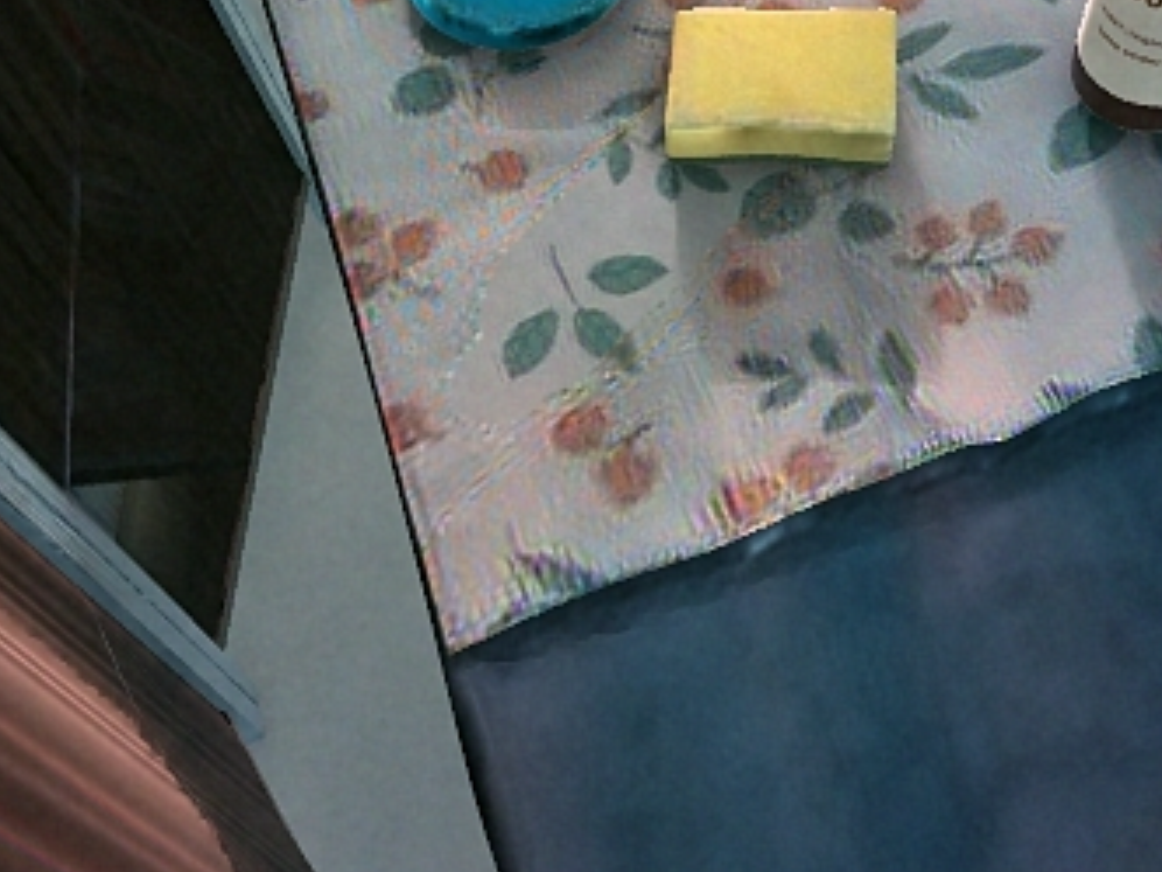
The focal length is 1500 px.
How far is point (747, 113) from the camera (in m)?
0.663
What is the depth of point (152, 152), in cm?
110.4
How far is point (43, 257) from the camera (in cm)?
92.8
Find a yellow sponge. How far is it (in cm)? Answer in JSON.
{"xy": [813, 78], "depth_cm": 66.8}
